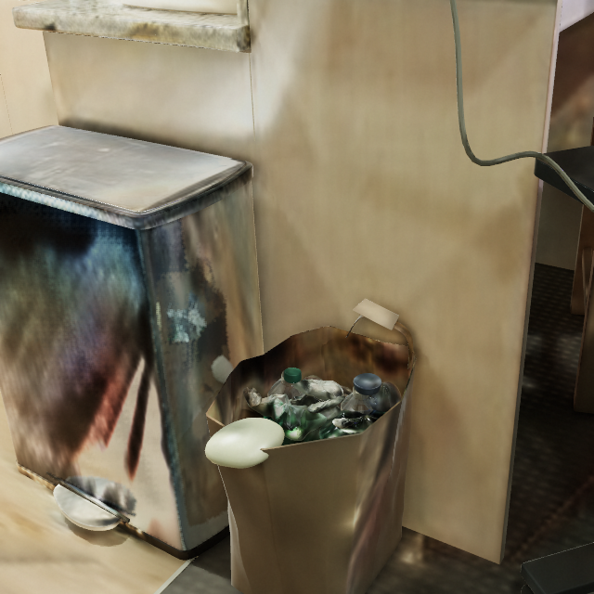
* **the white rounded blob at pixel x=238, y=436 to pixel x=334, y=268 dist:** 0.35 m
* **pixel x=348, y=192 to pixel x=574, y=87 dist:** 1.16 m
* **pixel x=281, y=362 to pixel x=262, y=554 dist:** 0.30 m
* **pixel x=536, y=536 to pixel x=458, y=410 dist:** 0.33 m
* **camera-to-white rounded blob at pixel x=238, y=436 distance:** 1.15 m
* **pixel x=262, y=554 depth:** 1.31 m
